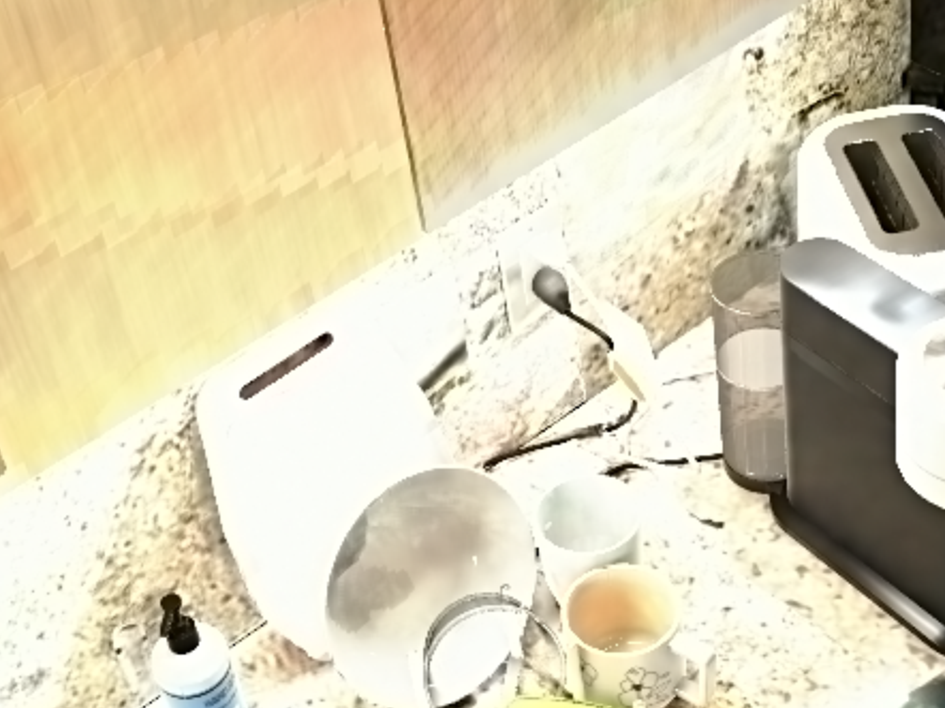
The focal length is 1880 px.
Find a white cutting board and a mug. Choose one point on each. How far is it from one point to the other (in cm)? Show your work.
White cutting board: at (283, 522), depth ~ 162.3 cm
Mug: at (616, 638), depth ~ 165.1 cm
Gap in the image plane ~ 31.1 cm
Depth gap = 165.1 - 162.3 = 2.8 cm
Distance = sqrt(gap in the image plane**2 + depth gap**2) = sqrt(31.1**2 + 2.8**2) = 31.2 cm
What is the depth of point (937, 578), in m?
1.570
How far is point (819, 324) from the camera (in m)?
1.545
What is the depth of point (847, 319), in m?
1.508
